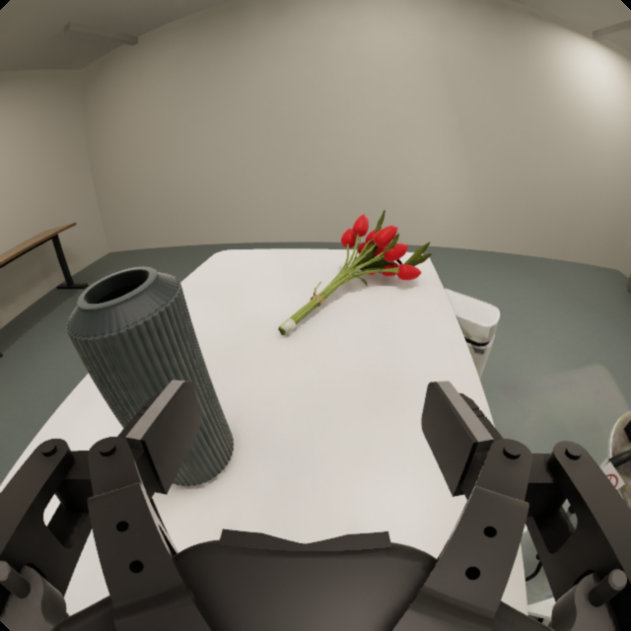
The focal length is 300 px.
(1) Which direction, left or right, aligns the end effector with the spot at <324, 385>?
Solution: right
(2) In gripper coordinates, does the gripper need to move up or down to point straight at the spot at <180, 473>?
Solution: down
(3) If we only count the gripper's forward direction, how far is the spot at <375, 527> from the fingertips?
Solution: 0.054 meters
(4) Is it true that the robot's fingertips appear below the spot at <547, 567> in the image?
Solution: no
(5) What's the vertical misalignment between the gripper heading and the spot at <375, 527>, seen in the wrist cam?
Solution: down 0.174 meters
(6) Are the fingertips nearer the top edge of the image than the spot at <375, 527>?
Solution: yes
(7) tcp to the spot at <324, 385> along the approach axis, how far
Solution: 0.231 meters
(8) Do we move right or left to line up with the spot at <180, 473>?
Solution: left
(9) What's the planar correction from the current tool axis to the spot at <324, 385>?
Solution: right 0.014 meters, then down 0.128 meters
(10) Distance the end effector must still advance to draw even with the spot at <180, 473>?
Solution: 0.084 meters
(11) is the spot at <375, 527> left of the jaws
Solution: no
